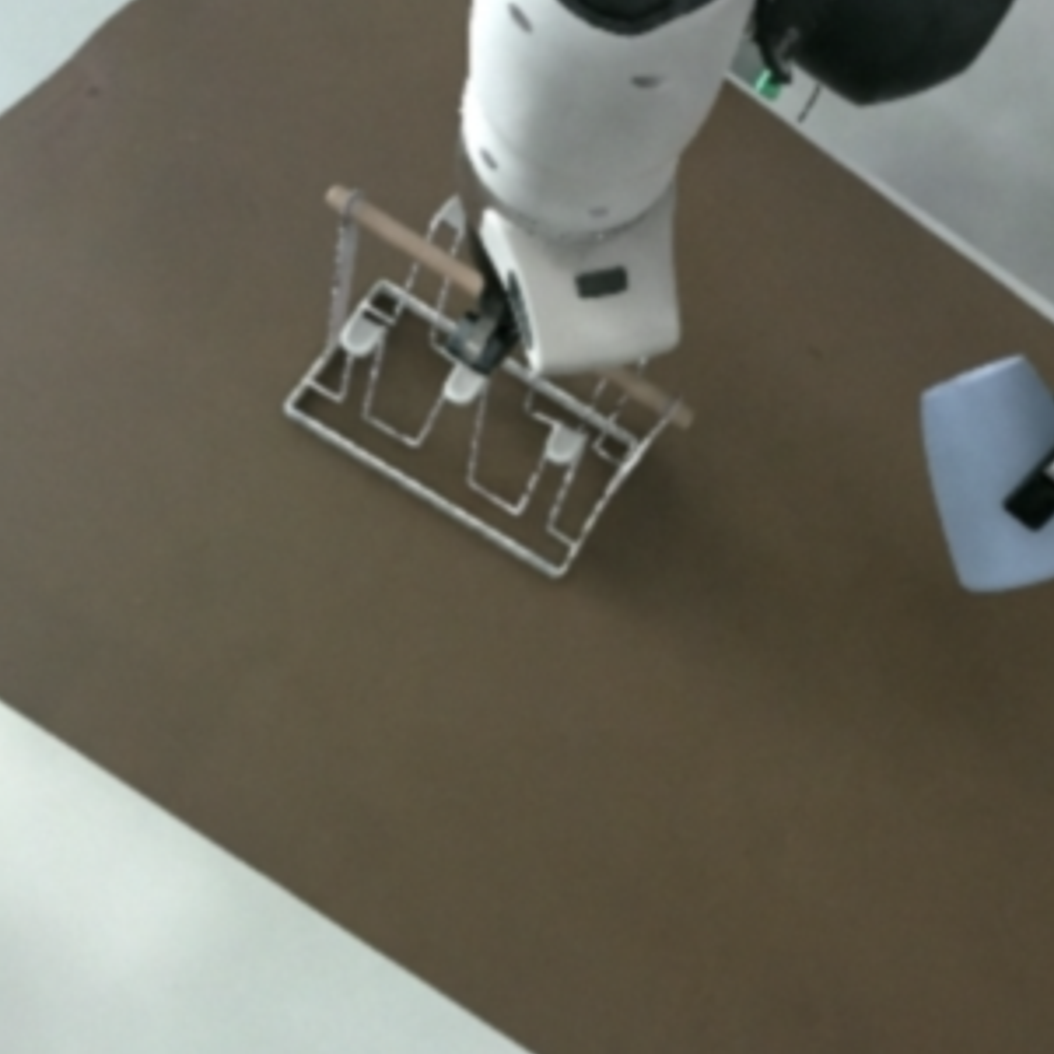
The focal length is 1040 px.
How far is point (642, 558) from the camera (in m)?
0.790
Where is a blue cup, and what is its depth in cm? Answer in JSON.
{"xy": [978, 439], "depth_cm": 51.4}
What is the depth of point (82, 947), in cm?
61.5
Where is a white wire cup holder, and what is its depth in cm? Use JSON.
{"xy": [463, 383], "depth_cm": 61.1}
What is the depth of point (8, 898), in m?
0.612
